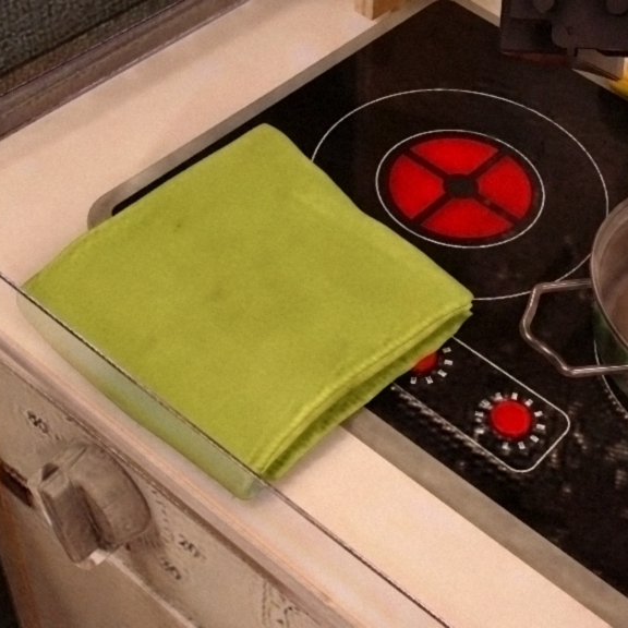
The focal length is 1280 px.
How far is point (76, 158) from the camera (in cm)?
44.8
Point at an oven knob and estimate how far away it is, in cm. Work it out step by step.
Position in the image: (87, 487)
Edges: (56, 455), (120, 547)
Apparent size = sqrt((120 - 56)**2 + (547 - 455)**2) = 112 px
Actual size ~ 3.7 cm
Depth = focal length * actual size / apparent size = 1280 * 3.7 / 112 = 42.3 cm
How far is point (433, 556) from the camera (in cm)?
36.1
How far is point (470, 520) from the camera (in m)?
0.369
